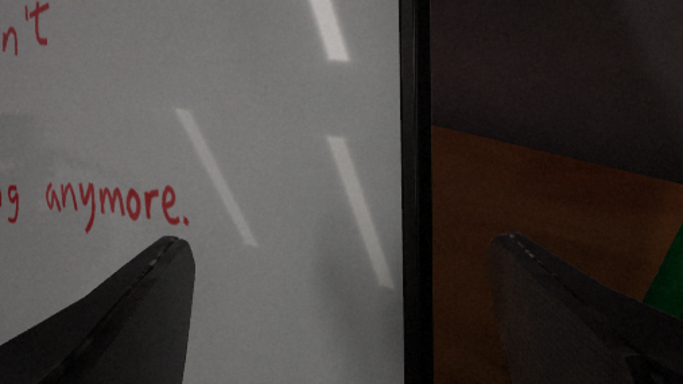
Q: Camera-to-spot at pixel (x=65, y=377) range? Answer in a sentence.
A: It's 86mm away.
Q: Report the depth value at the spot at pixel (x=47, y=27). Answer in a sentence.
A: I'd say 268mm.
Q: Out of the spot at pixel (x=245, y=340) and the spot at pixel (x=396, y=352), which one is the farther away? Answer in a sentence.
A: The spot at pixel (x=245, y=340) is further.
Q: how far away is the spot at pixel (x=461, y=275) from the camera in this shot
Answer in a sentence.
A: Its depth is about 297mm.
Q: For this image, determine the depth of the spot at pixel (x=165, y=186). Tell me briefly.
A: Somewhere near 226mm.
Q: What depth does the camera see the spot at pixel (x=163, y=209) at? Tell me briefly.
A: Roughly 228mm.
Q: For the log: distance between the spot at pixel (x=65, y=377) and the spot at pixel (x=461, y=275)? Tell me briefly.
A: Just about 228mm.
